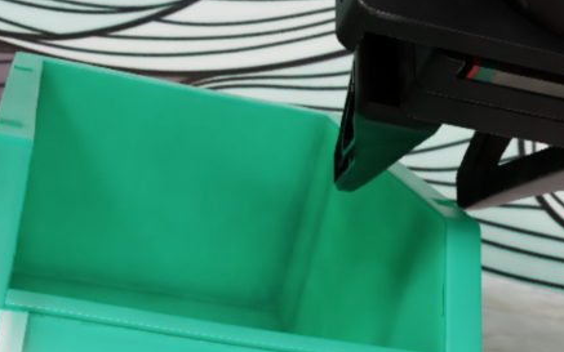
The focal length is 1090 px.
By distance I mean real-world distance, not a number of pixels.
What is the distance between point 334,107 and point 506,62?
14.38 inches

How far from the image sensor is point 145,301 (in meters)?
0.387

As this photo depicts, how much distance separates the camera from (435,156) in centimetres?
58.3

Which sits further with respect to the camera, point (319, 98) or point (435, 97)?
point (319, 98)

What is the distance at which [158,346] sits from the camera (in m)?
0.240

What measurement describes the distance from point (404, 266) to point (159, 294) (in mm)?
133

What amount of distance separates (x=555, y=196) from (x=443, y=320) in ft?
1.089

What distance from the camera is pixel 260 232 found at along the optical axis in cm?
40.0

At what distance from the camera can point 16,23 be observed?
0.616m

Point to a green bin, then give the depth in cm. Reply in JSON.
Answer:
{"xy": [289, 294], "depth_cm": 39.4}

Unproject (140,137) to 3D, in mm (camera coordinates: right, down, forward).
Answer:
(-50, -14, 384)

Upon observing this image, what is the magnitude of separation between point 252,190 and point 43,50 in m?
0.261

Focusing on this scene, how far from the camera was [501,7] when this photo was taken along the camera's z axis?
220mm

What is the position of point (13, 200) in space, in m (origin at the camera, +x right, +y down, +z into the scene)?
(-0.059, 0.005, 0.240)

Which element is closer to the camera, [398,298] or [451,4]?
[451,4]

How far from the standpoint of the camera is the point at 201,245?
1.304 ft

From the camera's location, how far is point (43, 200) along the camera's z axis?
1.257 ft
